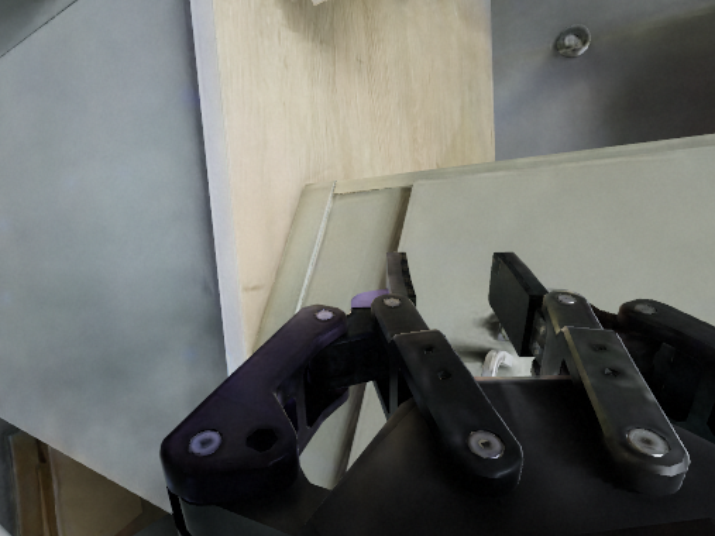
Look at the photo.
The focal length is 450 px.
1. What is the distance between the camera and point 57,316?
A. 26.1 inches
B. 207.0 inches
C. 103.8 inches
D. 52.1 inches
A.
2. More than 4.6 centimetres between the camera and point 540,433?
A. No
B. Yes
B.
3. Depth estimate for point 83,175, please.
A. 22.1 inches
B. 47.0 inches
A.
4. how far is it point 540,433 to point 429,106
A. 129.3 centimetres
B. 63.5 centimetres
B.
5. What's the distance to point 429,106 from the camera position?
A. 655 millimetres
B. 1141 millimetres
A.
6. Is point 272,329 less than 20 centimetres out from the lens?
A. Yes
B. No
B.
